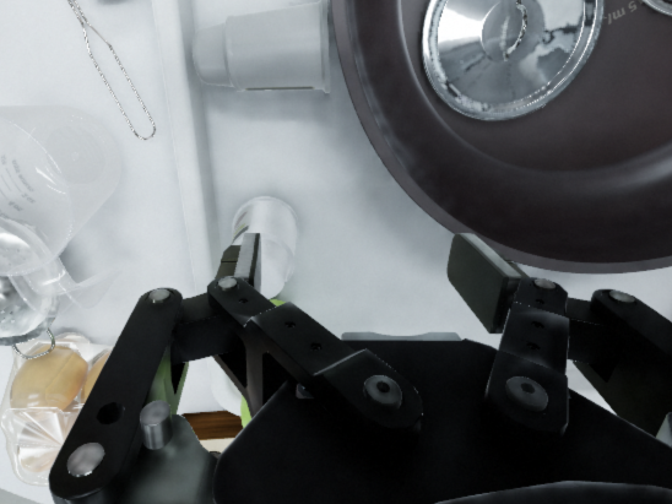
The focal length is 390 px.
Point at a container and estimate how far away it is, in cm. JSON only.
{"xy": [299, 32], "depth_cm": 18.8}
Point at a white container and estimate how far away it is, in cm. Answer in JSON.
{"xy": [263, 218], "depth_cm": 23.4}
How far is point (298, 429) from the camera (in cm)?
7.2
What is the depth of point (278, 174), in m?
0.26
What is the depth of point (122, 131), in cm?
25.4
